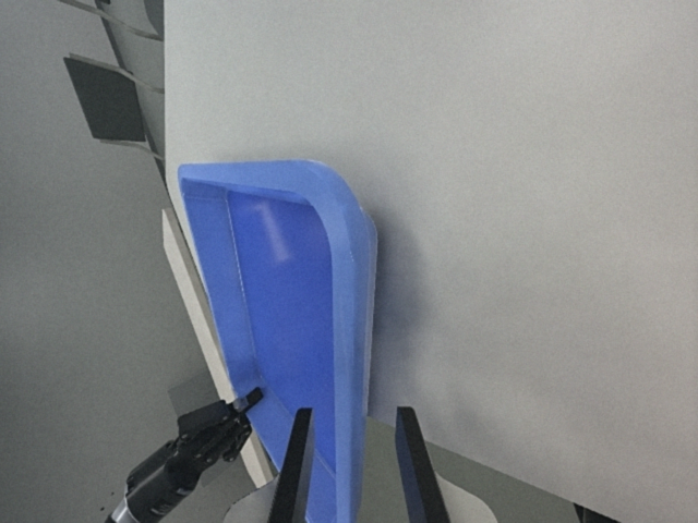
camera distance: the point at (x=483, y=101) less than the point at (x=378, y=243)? Yes
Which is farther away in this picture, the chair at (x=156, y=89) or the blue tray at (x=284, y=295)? The chair
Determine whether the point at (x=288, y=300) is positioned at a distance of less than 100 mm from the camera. No
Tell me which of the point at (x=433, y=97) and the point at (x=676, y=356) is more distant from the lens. The point at (x=433, y=97)
